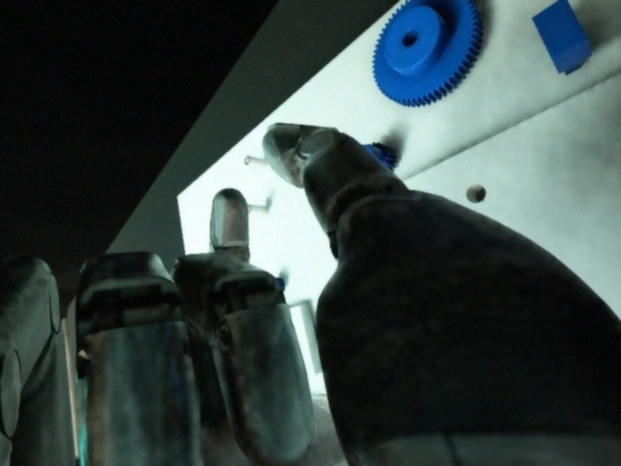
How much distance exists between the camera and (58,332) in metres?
0.069

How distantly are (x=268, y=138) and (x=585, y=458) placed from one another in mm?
108

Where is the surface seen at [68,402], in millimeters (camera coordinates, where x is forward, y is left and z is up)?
(72, 49, -35)

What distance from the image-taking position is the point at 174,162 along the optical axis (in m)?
0.432

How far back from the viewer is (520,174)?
0.159 m

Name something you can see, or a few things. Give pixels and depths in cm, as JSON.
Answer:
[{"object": "blue small block", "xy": [563, 44], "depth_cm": 13.9}]

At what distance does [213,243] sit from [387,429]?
0.377 feet

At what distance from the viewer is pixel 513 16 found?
0.575 ft

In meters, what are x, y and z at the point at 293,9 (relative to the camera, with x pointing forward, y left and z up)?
(0.295, 0.014, 0.186)

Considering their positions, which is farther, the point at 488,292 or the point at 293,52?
the point at 293,52

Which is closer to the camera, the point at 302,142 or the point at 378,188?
the point at 378,188

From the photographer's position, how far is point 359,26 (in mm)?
248

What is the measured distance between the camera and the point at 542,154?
0.154m

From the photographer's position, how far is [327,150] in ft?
0.317

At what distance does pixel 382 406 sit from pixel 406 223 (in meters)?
0.031

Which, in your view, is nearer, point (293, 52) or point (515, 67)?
point (515, 67)

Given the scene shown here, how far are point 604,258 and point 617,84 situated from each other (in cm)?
6.8

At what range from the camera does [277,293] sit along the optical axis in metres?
0.072
